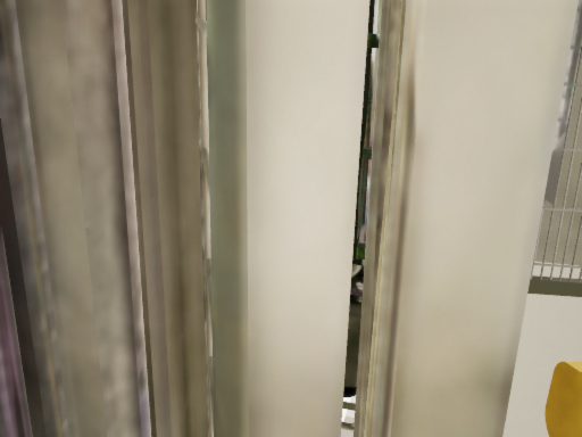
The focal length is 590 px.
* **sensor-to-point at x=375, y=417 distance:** 11.3 centimetres
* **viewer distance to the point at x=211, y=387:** 27.3 centimetres
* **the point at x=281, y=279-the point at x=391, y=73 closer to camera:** the point at x=281, y=279
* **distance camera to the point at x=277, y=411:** 9.1 centimetres
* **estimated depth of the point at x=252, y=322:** 8.6 centimetres
